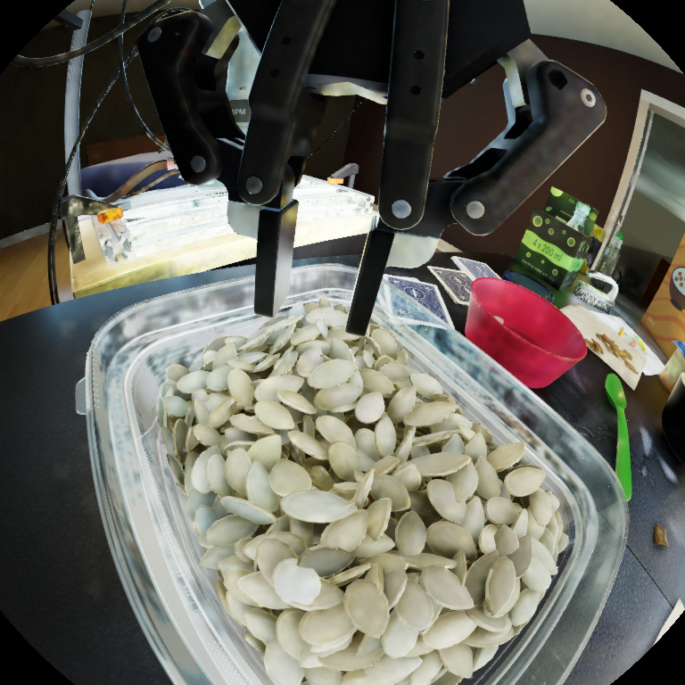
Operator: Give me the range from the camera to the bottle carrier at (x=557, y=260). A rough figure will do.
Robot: Roughly 42 centimeters from the viewpoint.
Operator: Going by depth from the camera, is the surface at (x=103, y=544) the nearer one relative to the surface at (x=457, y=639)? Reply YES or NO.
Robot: NO
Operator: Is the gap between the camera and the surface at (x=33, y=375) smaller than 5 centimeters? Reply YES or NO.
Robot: NO
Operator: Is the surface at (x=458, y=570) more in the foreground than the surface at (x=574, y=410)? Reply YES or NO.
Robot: YES
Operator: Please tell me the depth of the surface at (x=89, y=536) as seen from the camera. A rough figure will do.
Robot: Roughly 8 centimeters.
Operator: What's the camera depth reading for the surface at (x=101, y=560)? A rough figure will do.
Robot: Estimated at 7 centimeters.
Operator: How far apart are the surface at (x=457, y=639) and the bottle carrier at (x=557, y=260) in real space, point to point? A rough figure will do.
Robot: 56 centimeters or so.
